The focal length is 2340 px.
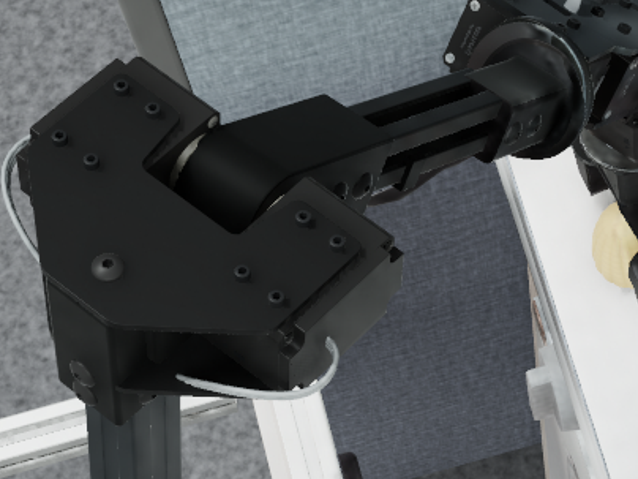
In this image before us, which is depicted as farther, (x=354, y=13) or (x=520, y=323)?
(x=520, y=323)

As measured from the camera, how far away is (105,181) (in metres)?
0.63

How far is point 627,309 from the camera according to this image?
3.294ft

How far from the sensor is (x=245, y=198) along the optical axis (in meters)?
0.64

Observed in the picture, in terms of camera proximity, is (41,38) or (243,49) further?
(41,38)

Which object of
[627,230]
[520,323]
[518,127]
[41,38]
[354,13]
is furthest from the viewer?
[41,38]

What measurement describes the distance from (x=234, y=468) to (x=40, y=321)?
19.2 centimetres

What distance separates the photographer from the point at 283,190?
643 millimetres

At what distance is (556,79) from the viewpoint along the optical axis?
77.8 cm

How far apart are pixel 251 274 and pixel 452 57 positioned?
0.22 m

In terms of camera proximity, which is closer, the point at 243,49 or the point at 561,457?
the point at 243,49

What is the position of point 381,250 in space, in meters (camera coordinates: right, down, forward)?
(0.017, 0.003, 0.622)

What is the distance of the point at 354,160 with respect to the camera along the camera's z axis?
671 mm

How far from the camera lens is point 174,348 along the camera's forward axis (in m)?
0.63

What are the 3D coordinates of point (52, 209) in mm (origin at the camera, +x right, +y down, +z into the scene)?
(-71, -8, 625)

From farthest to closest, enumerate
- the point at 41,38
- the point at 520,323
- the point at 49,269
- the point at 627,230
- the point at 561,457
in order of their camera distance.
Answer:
1. the point at 41,38
2. the point at 520,323
3. the point at 561,457
4. the point at 627,230
5. the point at 49,269

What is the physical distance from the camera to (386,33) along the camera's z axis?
1.10m

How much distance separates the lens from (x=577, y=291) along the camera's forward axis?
1.01 meters

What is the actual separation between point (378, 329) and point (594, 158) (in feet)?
1.70

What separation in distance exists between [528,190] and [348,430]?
1.751ft

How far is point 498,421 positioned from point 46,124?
3.220ft

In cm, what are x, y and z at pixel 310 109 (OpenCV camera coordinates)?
(-0.3, -3.8, 68.2)

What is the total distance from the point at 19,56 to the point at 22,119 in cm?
5.7
